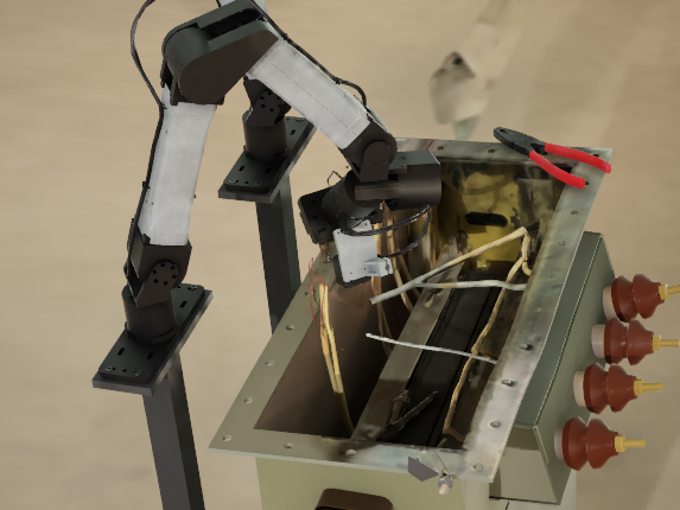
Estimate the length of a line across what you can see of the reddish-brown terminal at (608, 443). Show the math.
Real size ≈ 11.2 cm
Edges: (554, 443), (645, 443)
Size in the image = 645 - 554 = 91 px
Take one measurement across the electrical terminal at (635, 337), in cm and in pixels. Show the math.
Real size ≈ 6.1 cm
Edges: (635, 319), (635, 365)
Size in the image = 365 - 319 = 46 px
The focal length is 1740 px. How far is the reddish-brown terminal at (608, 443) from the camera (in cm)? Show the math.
Distance from the camera = focal length × real size / size in the image = 1740 × 11.2 / 91 = 214.2 cm
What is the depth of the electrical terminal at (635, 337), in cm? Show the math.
Distance from the camera = focal length × real size / size in the image = 1740 × 6.1 / 46 = 230.7 cm
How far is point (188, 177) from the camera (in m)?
2.078
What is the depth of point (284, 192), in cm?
257.0
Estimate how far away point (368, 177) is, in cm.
213.4
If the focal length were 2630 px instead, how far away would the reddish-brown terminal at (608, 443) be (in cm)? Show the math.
Distance from the camera = focal length × real size / size in the image = 2630 × 11.2 / 91 = 323.7 cm
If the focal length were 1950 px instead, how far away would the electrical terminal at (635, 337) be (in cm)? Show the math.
Distance from the camera = focal length × real size / size in the image = 1950 × 6.1 / 46 = 258.6 cm
